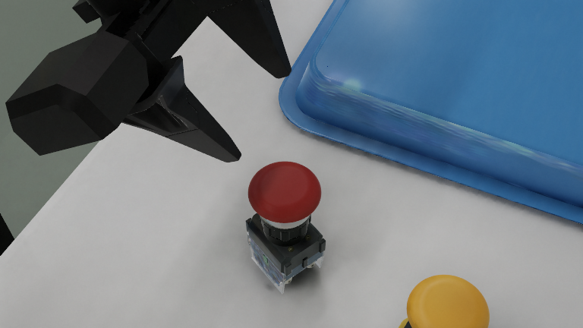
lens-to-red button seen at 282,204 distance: 393 mm
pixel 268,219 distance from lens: 394 mm
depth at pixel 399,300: 449 mm
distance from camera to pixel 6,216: 1412 mm
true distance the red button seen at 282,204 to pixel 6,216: 1152 mm
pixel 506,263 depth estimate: 464 mm
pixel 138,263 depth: 464 mm
